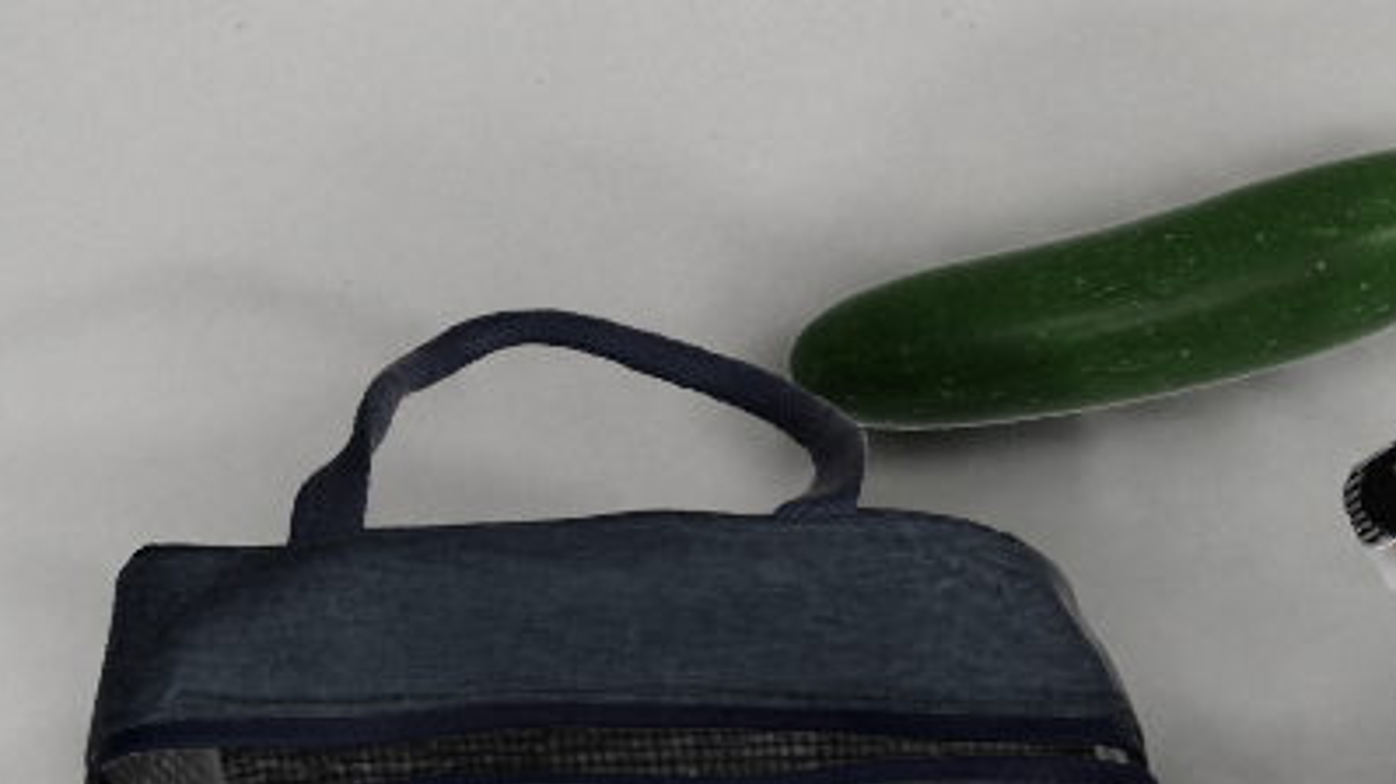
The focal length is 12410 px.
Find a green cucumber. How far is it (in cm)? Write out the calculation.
Location: (921, 358)
Edges: (1131, 217), (1178, 391)
Span in the image = √((1178 − 1131)² + (391 − 217)²) = 180 px
Physical span ≈ 4.2 cm
Depth = focal length × physical span ÷ span in the image = 12410 × 4.2 ÷ 180 = 289.6 cm
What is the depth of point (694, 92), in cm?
291.9
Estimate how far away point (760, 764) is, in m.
2.871
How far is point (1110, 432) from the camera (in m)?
2.892
